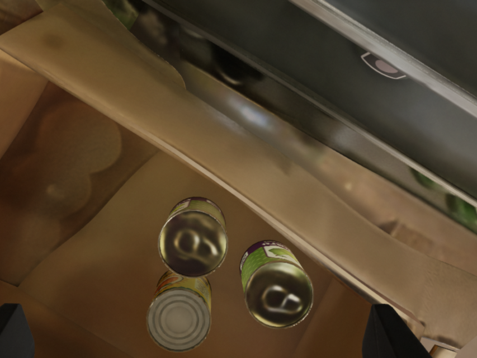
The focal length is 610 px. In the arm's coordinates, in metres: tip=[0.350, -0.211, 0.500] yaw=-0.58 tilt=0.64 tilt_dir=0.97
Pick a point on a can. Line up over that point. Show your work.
Can: pixel (184, 307)
Where the gripper would land: (209, 170)
Gap right in the image ~ -0.021 m
Gap up in the image ~ -0.110 m
Image right, in the arm's axes = (cos(yaw), sin(yaw)) = (cos(-0.58), sin(-0.58)) = (0.836, -0.548)
Image up, in the arm's axes = (-sin(yaw), cos(yaw)) = (0.548, 0.836)
Move = gap right * image right + gap up * image up = -0.021 * (0.836, -0.548) + (-0.110) * (0.548, 0.836) = (-0.078, -0.080) m
Target = tip + move = (0.350, -0.211) + (-0.078, -0.080) = (0.272, -0.291) m
Length of the move = sqrt((-0.078)**2 + (-0.080)**2) = 0.112 m
Already lined up (within 0.02 m)? 0.112 >= 0.02, so no
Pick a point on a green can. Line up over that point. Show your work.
Green can: pixel (197, 220)
Where the gripper would land: (209, 170)
Gap right in the image ~ -0.010 m
Gap up in the image ~ -0.034 m
Image right, in the arm's axes = (cos(yaw), sin(yaw)) = (cos(-0.58), sin(-0.58)) = (0.836, -0.548)
Image up, in the arm's axes = (-sin(yaw), cos(yaw)) = (0.548, 0.836)
Move = gap right * image right + gap up * image up = -0.010 * (0.836, -0.548) + (-0.034) * (0.548, 0.836) = (-0.027, -0.023) m
Target = tip + move = (0.350, -0.211) + (-0.027, -0.023) = (0.323, -0.234) m
Length of the move = sqrt((-0.027)**2 + (-0.023)**2) = 0.035 m
Already lined up (within 0.02 m)? 0.035 >= 0.02, so no
